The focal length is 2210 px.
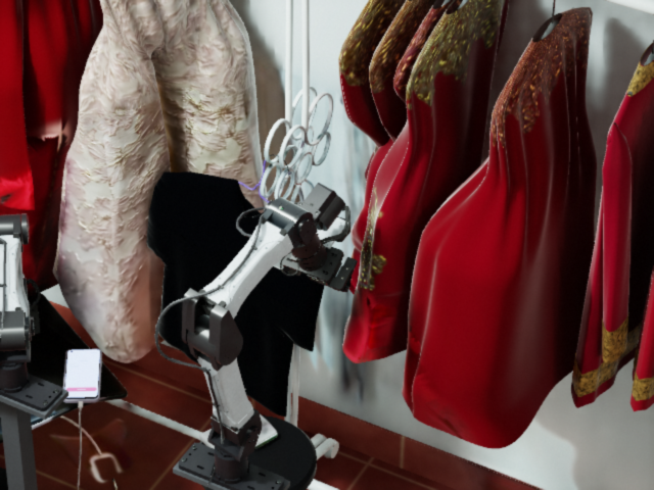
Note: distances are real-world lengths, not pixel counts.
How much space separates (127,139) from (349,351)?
64.2 centimetres

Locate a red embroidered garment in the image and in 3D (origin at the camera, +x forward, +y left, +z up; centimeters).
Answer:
(432, 236), at (402.7, -19.2, 1.6)

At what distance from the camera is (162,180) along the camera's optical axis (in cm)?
451.6

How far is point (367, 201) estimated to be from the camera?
4229 millimetres

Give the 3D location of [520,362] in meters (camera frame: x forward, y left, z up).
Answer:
(4.127, -0.361, -0.220)

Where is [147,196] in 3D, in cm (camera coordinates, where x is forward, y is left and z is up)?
(455.6, 36.9, 10.0)

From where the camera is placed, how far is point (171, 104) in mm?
4530

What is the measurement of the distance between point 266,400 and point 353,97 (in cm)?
87.3

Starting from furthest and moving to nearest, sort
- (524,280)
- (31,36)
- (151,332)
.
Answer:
(151,332), (31,36), (524,280)

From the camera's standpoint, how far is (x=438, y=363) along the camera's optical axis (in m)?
4.106

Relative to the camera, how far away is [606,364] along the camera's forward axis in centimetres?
421.0

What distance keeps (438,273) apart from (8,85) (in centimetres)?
98.1

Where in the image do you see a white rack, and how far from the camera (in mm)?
[284,147], 4339 mm

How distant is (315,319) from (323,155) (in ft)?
1.119

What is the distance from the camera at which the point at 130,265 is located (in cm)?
463.1

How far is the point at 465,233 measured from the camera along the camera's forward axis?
3.984 meters

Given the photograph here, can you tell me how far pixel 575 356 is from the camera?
13.823 feet

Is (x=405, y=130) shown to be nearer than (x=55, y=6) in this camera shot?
Yes

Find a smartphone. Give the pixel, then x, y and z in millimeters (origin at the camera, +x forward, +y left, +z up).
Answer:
(88,379), at (4715, 508, -286)
